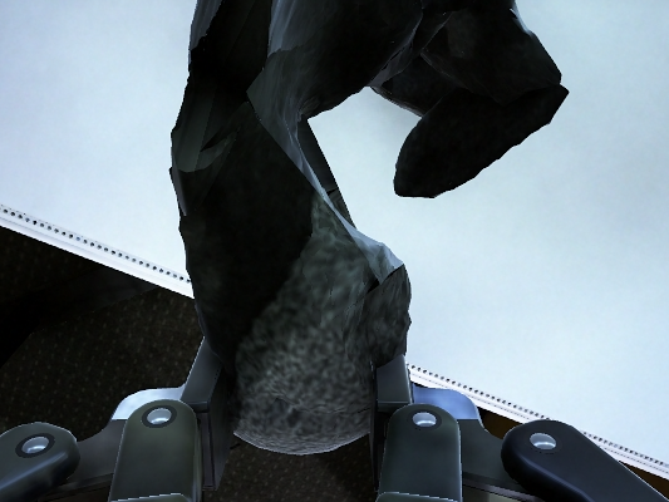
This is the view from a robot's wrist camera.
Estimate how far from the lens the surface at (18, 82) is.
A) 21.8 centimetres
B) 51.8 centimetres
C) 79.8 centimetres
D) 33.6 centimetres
A
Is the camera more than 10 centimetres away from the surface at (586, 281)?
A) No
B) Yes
B
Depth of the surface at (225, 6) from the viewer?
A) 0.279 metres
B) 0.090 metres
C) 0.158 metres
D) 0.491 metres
B
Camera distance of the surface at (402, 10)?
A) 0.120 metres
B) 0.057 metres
A
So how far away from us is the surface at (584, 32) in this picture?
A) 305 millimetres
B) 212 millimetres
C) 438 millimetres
B
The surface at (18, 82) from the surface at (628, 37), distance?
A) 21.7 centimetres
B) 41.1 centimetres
A
